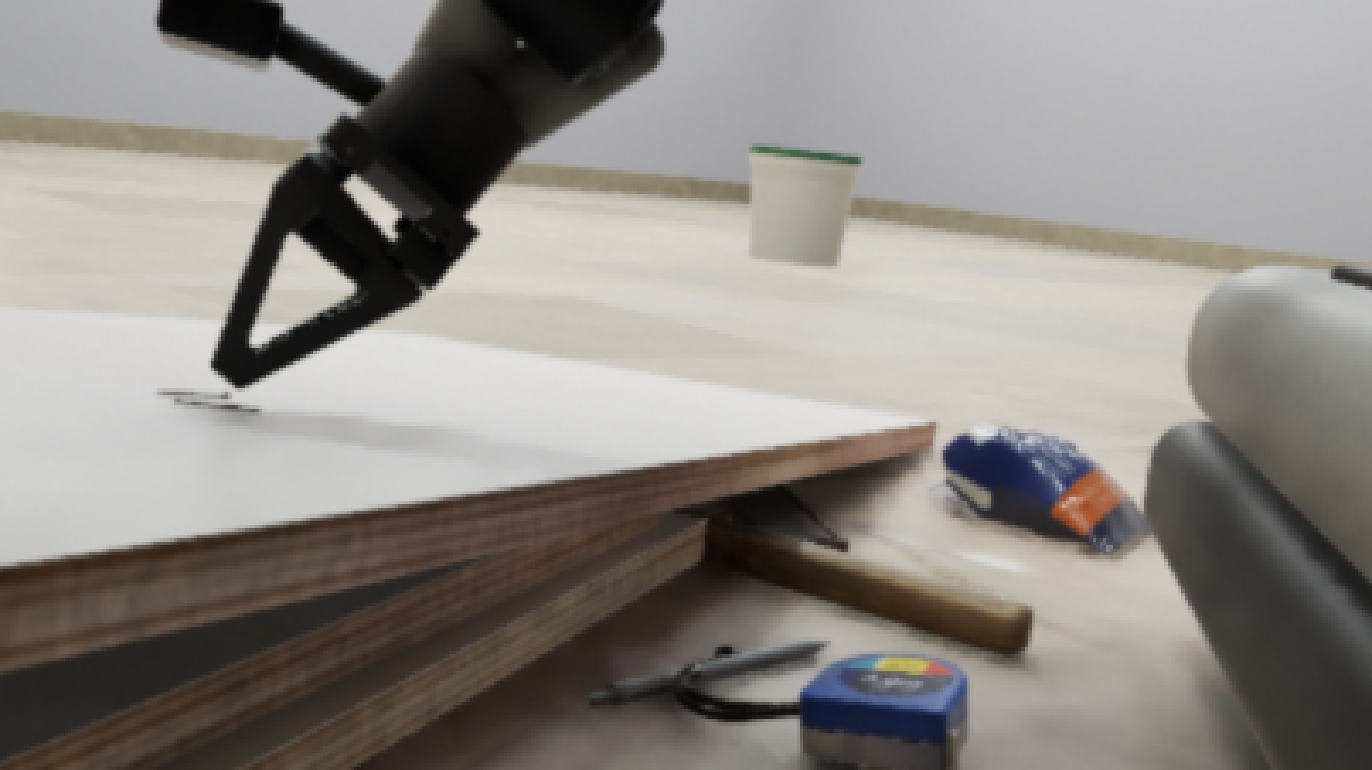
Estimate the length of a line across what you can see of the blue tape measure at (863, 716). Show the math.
True size ≈ 10.7 cm
Edge pixels: (691, 710), (969, 721)
Size in pixels = √((969 − 691)² + (721 − 710)²) = 278 px
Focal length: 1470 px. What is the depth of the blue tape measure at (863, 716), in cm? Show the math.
Depth = focal length × true size ÷ size in pixels = 1470 × 10.7 ÷ 278 = 56.6 cm
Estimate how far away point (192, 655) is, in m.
0.42
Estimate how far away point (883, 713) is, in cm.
53.8
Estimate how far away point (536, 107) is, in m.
0.57
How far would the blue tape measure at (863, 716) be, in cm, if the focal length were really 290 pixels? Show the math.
Depth = focal length × true size ÷ size in pixels = 290 × 10.7 ÷ 278 = 11.2 cm
